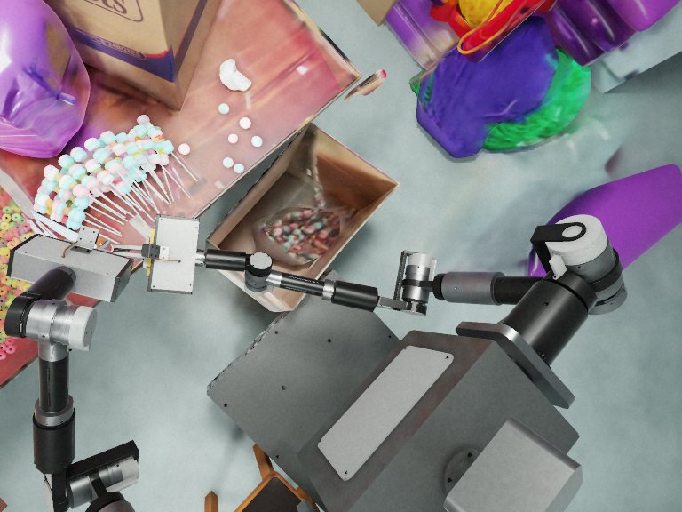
* **Euclidean distance the colourful candy at (316, 233) to the skewer at (130, 160):** 2.7 feet
* **Euclidean distance the spot at pixel (75, 247) to the spot at pixel (27, 64):** 1.0 feet
* **Euclidean distance the spot at pixel (556, 107) to the spot at pixel (453, 203):** 1.8 feet
* **Euclidean distance the spot at pixel (337, 156) to the spot at pixel (293, 96):** 1.0 feet
* **estimated depth of the spot at pixel (293, 96):** 4.0 feet
